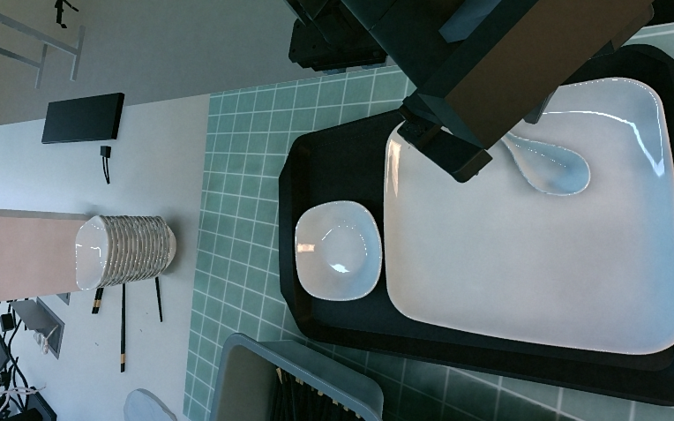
Identify the one closer to the camera: the black rectangular slab at <101, 119> or the blue grey bin at <242, 374>.
The blue grey bin.
Identify the one closer to the camera: the white dish at <338, 237> or the white spoon at <542, 165>.
The white spoon.
Identify the one closer to the camera: the spot at <345, 231> or the spot at <193, 128>.
The spot at <345, 231>.
Identify the one closer to the camera: the spot at <649, 185> or the spot at <253, 205>.
The spot at <649, 185>.
Identify the one closer to the camera: the spot at <280, 193> or the spot at <505, 272>.
The spot at <505, 272>.
